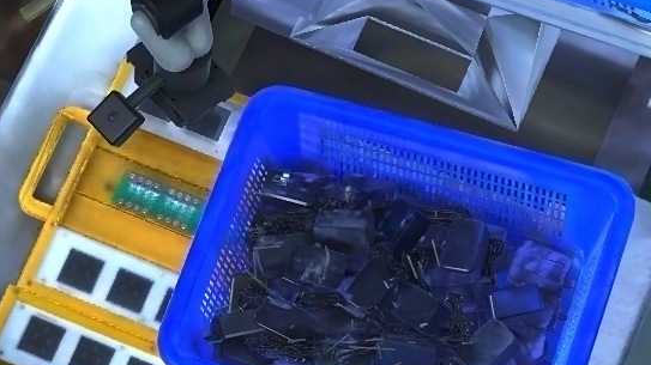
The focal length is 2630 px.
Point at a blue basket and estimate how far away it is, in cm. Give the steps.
Pixel: (511, 314)
Opposite edges: (202, 216), (598, 334)
Span in the image = sqrt((598 - 202)^2 + (334 - 216)^2) = 413 px
Physical span ≈ 42.2 cm
Distance from the camera = focal length * physical span / span in the image = 2630 * 42.2 / 413 = 268.7 cm
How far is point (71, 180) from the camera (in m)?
2.857
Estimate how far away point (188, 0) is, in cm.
255.4
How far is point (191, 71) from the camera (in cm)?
260.5
